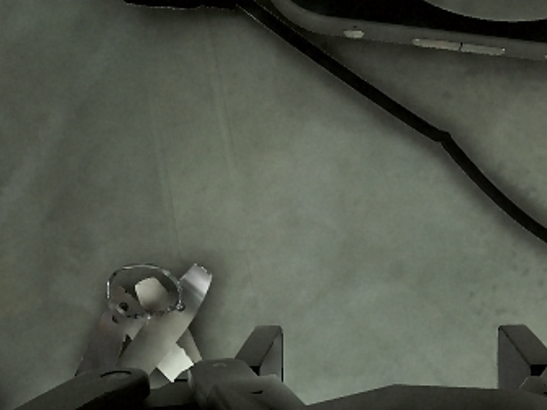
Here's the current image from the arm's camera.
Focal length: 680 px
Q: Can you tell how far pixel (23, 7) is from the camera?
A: 306 millimeters
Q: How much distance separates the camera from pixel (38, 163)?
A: 306 millimeters
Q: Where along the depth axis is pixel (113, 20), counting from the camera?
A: 305 millimeters
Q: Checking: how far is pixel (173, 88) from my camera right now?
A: 305 millimeters
